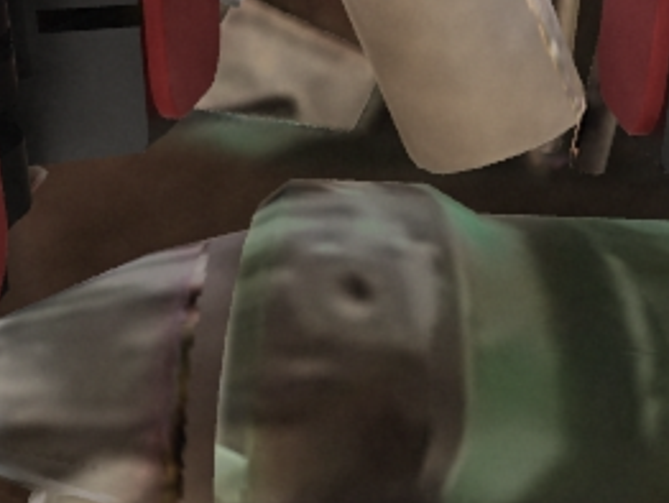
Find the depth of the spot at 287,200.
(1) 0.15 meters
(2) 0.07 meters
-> (1) 0.15 meters
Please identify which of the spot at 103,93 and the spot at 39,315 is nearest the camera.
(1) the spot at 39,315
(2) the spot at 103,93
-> (2) the spot at 103,93
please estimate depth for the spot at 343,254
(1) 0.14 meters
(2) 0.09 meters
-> (1) 0.14 meters
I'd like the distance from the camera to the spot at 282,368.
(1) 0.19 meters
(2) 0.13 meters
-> (2) 0.13 meters
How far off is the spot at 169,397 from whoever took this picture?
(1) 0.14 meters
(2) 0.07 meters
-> (1) 0.14 meters
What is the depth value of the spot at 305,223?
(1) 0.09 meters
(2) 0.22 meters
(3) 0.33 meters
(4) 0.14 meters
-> (4) 0.14 meters
